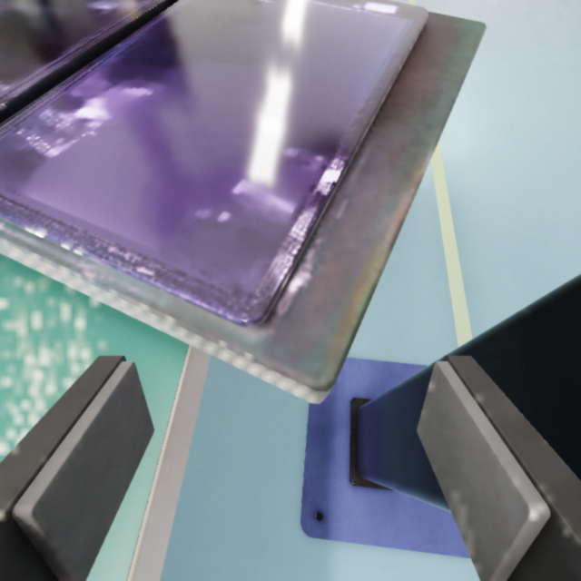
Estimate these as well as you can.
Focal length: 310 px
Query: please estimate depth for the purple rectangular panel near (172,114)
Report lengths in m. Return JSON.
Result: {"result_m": 0.153}
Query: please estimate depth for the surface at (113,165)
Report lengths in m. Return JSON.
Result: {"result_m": 0.136}
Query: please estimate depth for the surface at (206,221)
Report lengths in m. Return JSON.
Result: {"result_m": 0.121}
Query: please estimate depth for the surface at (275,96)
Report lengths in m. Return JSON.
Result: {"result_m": 0.160}
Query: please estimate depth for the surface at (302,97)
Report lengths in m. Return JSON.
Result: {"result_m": 0.159}
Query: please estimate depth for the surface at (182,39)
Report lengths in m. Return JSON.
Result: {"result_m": 0.187}
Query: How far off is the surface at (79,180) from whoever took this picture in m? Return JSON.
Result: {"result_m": 0.132}
